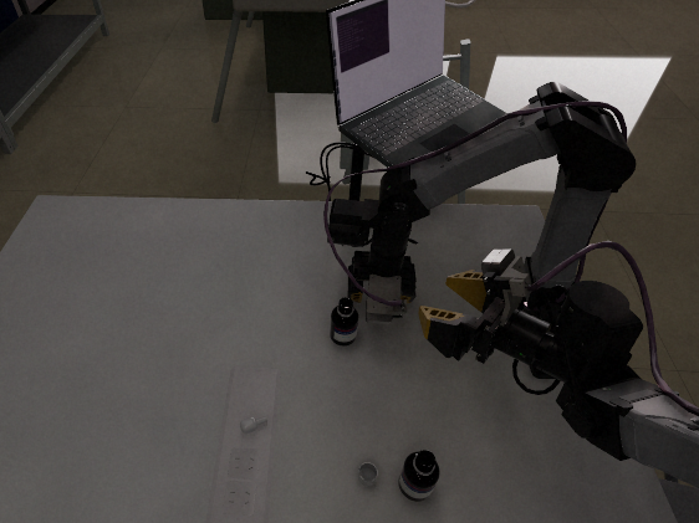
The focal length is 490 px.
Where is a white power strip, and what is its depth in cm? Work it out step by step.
Pixel: (239, 465)
Endpoints: (212, 481), (270, 486)
Size in the image = √((270 - 212)² + (486 - 481)²) = 58 px
Physical size ≈ 8.5 cm
Depth = focal length · physical size / size in the image = 490 · 8.5 / 58 = 71.8 cm
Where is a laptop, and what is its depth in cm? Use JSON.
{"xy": [371, 44], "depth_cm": 105.2}
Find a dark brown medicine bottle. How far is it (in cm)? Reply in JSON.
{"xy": [419, 481], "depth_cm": 64.1}
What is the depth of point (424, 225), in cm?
107.3
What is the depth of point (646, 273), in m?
1.912
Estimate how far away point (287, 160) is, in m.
2.489
